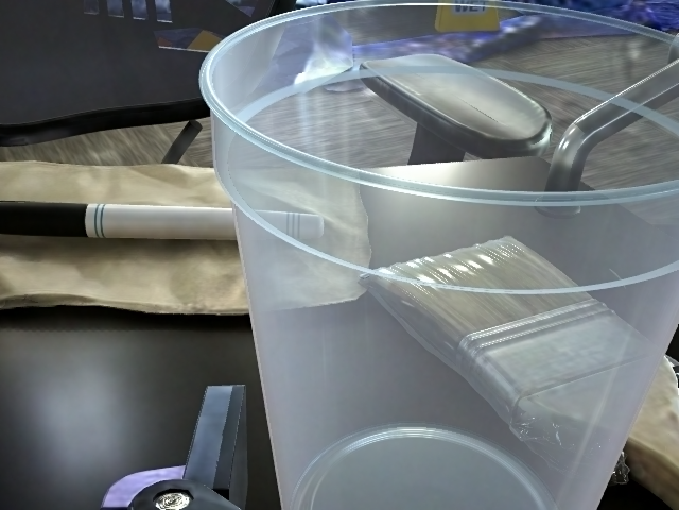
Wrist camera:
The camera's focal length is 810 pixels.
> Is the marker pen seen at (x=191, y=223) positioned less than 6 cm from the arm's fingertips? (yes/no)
No
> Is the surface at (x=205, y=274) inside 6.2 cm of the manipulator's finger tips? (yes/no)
No
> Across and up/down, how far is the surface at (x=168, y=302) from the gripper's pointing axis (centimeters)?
Left 7.5 cm, down 1.1 cm
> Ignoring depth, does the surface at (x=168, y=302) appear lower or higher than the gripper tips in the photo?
Higher
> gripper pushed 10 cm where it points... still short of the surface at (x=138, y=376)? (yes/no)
No
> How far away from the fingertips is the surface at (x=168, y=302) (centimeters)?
~12.3 cm
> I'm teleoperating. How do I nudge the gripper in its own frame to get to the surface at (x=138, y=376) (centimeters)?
Left 8.0 cm, down 2.3 cm, forward 6.7 cm
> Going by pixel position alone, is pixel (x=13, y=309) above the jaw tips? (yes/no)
Yes
